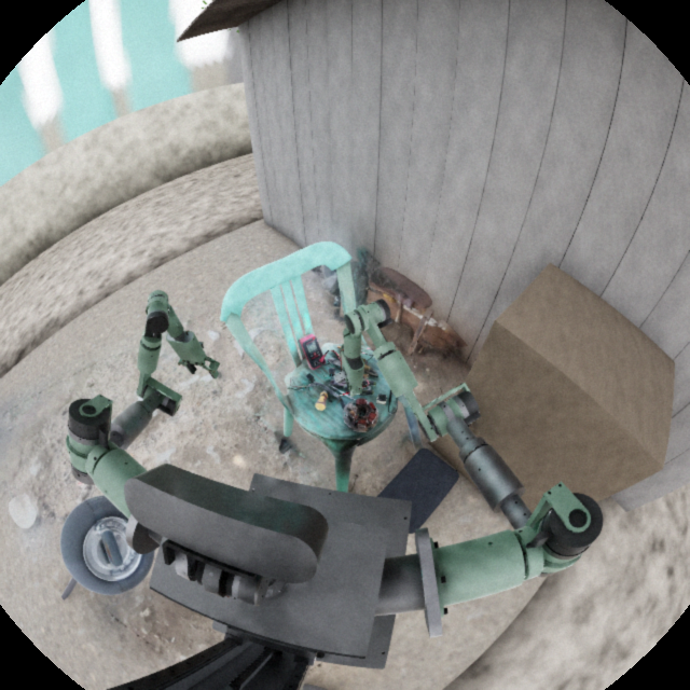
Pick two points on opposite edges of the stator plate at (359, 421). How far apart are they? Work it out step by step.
Actual size ≈ 11.4 cm
Edges: (360, 398), (360, 432)
Size in the image = 432 − 398 = 34 px
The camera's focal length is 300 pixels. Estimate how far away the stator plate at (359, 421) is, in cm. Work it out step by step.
Depth = focal length × actual size / size in the image = 300 × 11.4 / 34 = 100.6 cm
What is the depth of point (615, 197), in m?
0.587
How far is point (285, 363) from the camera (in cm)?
167.2
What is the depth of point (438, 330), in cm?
161.1
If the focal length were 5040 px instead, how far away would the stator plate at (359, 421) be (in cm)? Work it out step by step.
Depth = focal length × actual size / size in the image = 5040 × 11.4 / 34 = 1689.9 cm
